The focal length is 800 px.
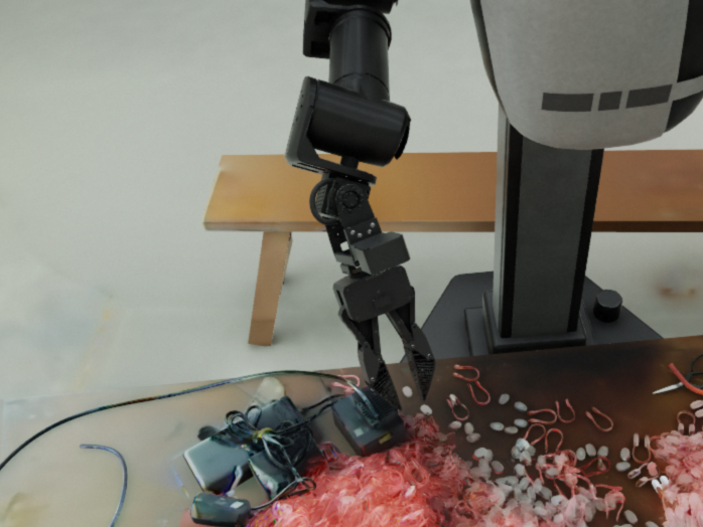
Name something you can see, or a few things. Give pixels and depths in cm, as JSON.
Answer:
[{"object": "bundled black cord", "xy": [256, 433], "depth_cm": 101.0}, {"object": "black power adapter", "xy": [217, 512], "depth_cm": 95.2}]

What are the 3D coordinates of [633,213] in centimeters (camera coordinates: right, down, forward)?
(58.4, -10.3, 164.6)

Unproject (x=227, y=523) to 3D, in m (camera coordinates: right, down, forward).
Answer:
(-0.148, 0.311, 0.950)

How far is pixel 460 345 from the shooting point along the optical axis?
1636 mm

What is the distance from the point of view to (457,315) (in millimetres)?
1692

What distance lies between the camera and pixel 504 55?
0.823 meters

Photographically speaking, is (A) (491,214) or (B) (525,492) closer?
(B) (525,492)

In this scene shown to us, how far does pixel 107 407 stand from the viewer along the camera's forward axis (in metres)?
1.125

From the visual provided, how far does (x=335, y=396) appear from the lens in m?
1.088

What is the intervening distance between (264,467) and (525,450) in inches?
12.99

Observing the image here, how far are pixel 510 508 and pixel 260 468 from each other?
1.006ft

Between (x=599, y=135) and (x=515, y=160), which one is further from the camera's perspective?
(x=515, y=160)

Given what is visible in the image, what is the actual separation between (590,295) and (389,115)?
94.2 centimetres

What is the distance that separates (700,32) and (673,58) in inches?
1.32

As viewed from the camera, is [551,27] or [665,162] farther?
[665,162]

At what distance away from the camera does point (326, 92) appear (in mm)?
890

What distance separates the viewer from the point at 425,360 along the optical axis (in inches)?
37.94

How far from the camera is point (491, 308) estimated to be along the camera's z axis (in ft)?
5.097
